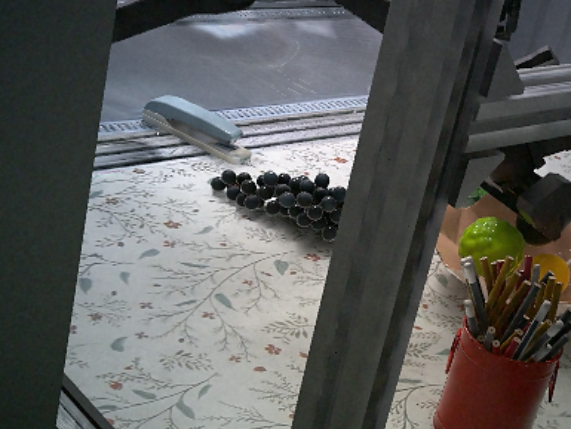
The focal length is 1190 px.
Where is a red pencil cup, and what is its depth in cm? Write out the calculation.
Position in the image: (476, 413)
Opposite edges: (446, 379), (538, 410)
Size in pixels = √((538 − 446)² + (410 − 379)²) = 97 px
Real size ≈ 8.9 cm
Depth = focal length × real size ÷ size in pixels = 1190 × 8.9 ÷ 97 = 109.2 cm
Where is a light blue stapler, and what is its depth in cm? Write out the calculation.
Position in the image: (208, 135)
Opposite edges: (148, 101), (252, 153)
Size in pixels = √((252 − 148)² + (153 − 101)²) = 116 px
Real size ≈ 15.6 cm
Depth = focal length × real size ÷ size in pixels = 1190 × 15.6 ÷ 116 = 160.0 cm
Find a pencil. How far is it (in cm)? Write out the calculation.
Position in the image: (499, 309)
Opposite edges: (489, 323), (518, 271)
Size in pixels = √((518 − 489)² + (323 − 271)²) = 60 px
Real size ≈ 5.7 cm
Depth = focal length × real size ÷ size in pixels = 1190 × 5.7 ÷ 60 = 113.0 cm
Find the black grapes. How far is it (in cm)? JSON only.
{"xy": [313, 196], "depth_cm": 140.2}
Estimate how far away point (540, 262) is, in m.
1.385
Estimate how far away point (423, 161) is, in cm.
59.2
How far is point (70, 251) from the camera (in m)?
0.466
